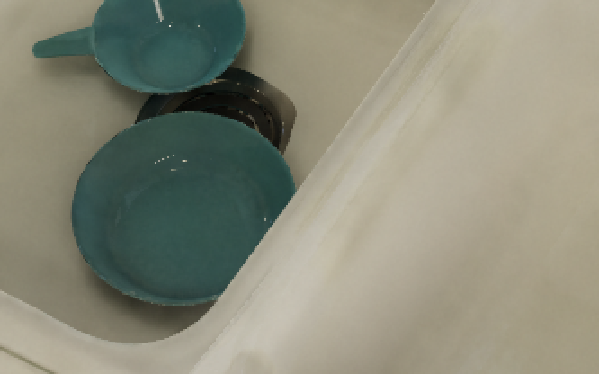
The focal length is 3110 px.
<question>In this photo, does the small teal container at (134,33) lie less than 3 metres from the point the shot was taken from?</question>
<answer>yep</answer>
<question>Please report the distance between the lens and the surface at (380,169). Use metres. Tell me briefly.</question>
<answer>Roughly 1.79 metres from the viewpoint.</answer>
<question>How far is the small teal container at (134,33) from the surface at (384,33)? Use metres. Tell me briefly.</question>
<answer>0.17 metres or so.</answer>
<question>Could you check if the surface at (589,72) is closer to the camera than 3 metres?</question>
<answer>yep</answer>
